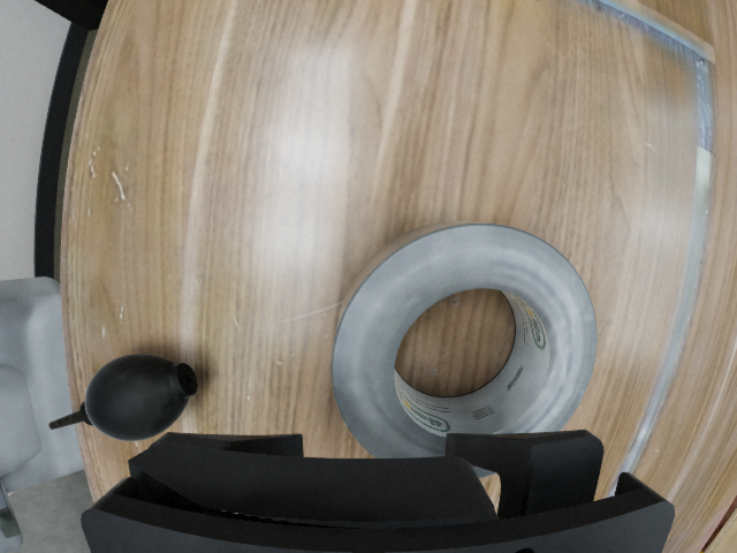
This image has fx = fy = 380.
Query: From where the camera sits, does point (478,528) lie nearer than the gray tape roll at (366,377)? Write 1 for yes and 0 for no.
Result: 1
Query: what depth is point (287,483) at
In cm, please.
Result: 6 centimetres
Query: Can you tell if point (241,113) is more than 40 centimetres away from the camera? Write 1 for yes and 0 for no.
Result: 0
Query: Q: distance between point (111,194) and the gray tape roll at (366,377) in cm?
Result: 20 centimetres
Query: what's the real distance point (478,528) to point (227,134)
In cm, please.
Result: 22 centimetres
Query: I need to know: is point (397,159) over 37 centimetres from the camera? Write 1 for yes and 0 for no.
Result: 0
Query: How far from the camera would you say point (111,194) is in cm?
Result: 21 centimetres
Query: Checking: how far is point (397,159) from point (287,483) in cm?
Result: 18 centimetres
